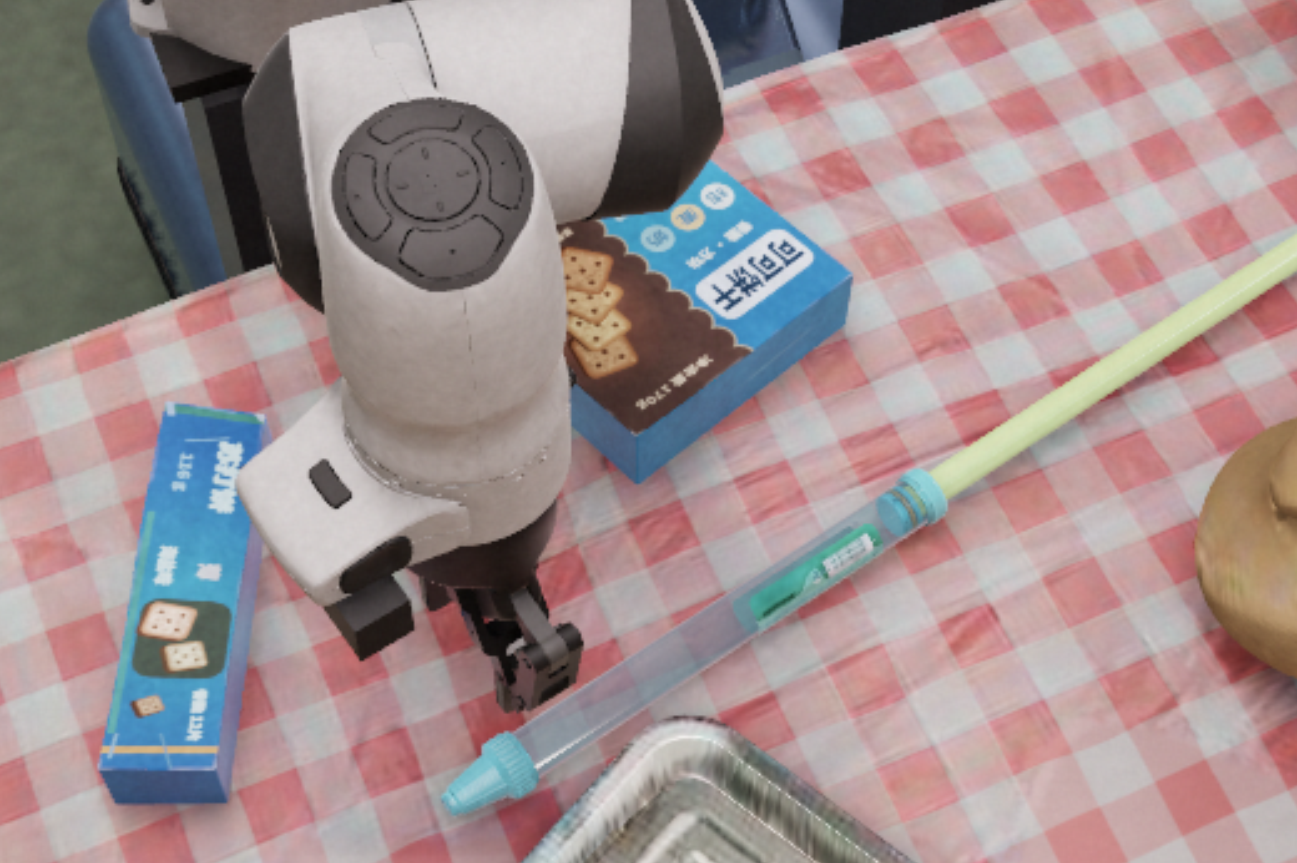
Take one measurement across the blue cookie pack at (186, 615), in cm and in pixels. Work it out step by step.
Real size ≈ 21.0 cm
Edges: (160, 802), (216, 409)
Apparent size = √((216 - 160)² + (802 - 409)²) = 397 px
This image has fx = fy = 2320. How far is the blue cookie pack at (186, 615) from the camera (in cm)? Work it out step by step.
Depth = focal length × real size / apparent size = 2320 × 21.0 / 397 = 122.7 cm
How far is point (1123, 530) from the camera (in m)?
1.23
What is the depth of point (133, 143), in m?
1.86
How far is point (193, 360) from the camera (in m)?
1.28
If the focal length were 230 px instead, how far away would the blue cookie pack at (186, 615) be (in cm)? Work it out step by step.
Depth = focal length × real size / apparent size = 230 × 21.0 / 397 = 12.2 cm
